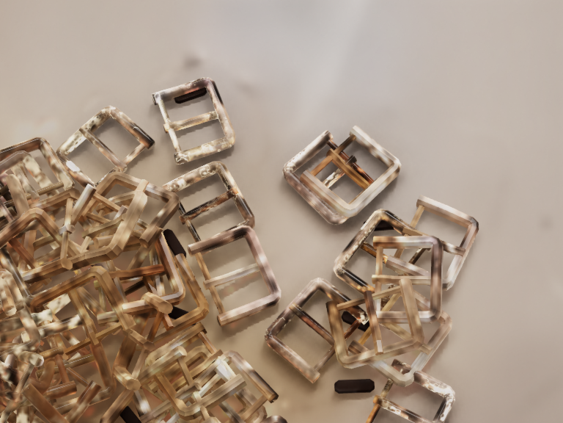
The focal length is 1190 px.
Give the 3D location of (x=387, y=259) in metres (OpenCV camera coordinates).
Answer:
(0.028, 0.013, 0.319)

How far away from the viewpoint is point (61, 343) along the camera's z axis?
0.313 metres

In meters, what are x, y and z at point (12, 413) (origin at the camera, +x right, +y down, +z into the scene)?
(-0.069, 0.052, 0.306)

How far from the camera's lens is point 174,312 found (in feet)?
1.043

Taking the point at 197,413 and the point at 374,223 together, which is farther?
the point at 374,223

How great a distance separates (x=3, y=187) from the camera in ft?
1.071

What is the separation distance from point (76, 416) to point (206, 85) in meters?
0.103

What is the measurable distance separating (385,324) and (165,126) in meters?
0.085

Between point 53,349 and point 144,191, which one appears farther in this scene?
point 144,191

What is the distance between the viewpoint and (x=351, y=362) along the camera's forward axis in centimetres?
30.8

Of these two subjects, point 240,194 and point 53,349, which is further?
point 240,194

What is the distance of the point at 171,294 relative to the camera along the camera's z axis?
1.027 feet

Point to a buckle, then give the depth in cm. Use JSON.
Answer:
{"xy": [362, 234], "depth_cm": 32.3}

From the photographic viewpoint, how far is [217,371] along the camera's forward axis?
0.305 m

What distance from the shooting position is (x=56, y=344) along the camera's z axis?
0.310 metres

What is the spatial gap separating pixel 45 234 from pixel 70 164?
0.022 m

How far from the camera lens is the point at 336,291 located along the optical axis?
12.47 inches

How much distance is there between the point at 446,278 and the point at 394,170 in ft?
0.114
